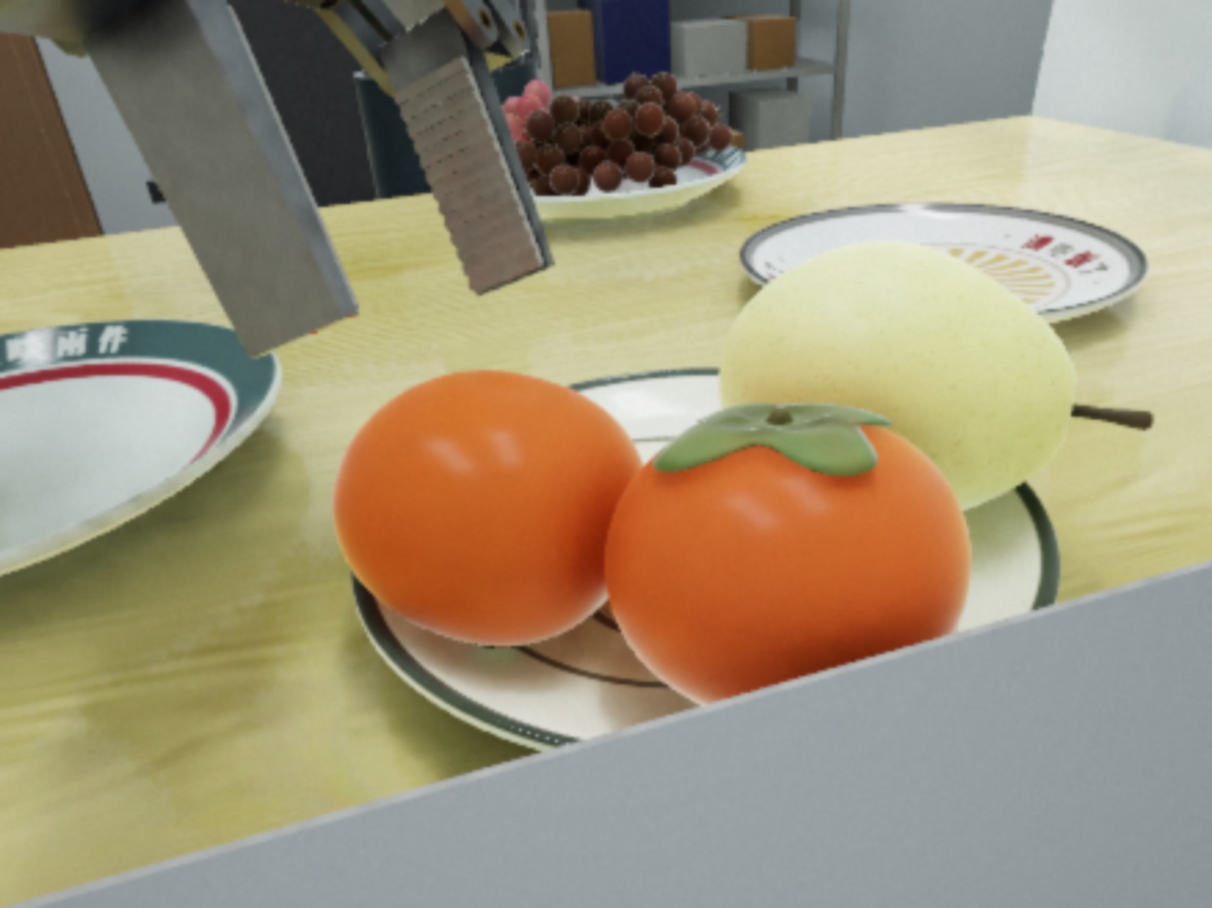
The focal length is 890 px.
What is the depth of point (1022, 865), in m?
0.183
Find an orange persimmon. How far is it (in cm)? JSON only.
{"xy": [481, 528], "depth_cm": 17.9}
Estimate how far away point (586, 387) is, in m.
0.307
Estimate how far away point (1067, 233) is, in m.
0.441
